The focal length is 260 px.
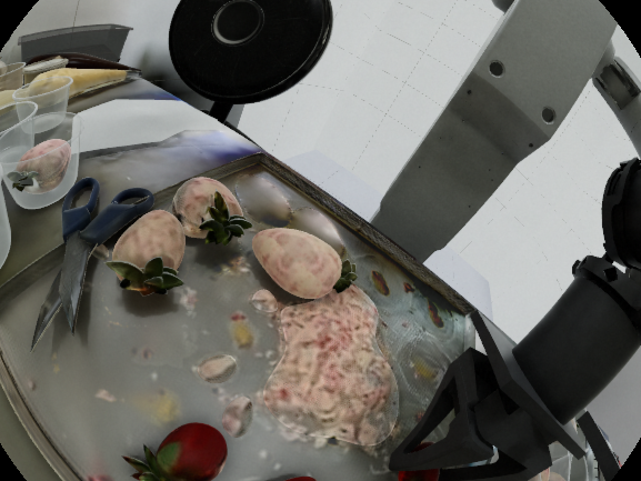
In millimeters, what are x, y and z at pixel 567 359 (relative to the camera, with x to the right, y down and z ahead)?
(106, 50, 65)

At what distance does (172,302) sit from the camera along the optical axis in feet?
0.499

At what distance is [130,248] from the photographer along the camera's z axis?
0.398ft

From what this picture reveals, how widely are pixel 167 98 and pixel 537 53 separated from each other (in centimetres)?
65.6

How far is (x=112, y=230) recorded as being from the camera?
14.5cm

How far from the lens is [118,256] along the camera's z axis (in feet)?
0.389

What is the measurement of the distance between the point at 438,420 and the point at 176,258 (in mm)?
193

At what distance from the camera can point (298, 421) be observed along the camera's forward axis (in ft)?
0.431

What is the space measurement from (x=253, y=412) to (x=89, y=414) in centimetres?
10.1

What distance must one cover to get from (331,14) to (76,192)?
629mm

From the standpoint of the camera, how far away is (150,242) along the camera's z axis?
130mm

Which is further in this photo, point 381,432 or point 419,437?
point 381,432

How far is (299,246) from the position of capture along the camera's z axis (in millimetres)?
177

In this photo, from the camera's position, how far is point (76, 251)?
114 mm

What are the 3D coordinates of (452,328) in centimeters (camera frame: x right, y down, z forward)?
(15.5, 10.1, 26.2)

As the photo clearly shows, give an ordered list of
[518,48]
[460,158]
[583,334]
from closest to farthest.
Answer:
[583,334]
[518,48]
[460,158]

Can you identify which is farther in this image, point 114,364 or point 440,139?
point 440,139
